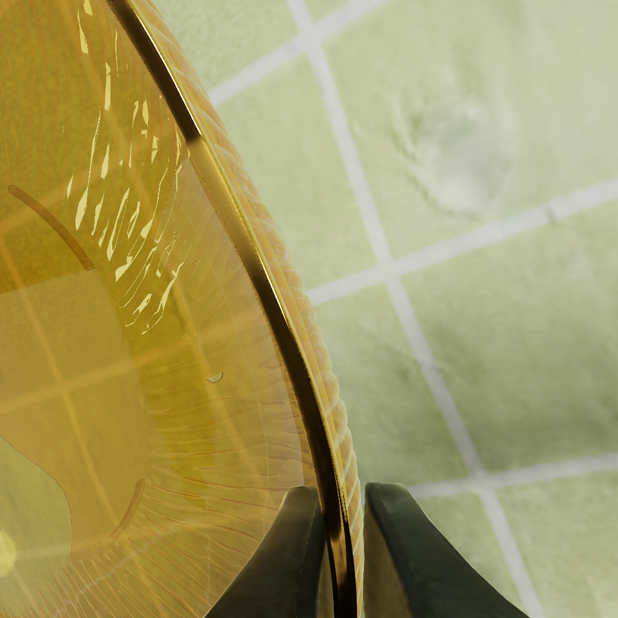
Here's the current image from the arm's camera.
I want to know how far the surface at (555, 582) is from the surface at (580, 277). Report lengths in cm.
Approximately 5.4 centimeters.
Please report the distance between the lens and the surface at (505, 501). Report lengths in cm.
Approximately 12.3 centimeters.
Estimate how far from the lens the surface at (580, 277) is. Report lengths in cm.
Approximately 10.5 centimeters.
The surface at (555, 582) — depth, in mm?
Approximately 124 millimeters.
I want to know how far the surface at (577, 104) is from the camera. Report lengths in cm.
Approximately 9.9 centimeters.
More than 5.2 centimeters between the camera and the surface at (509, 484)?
Yes.
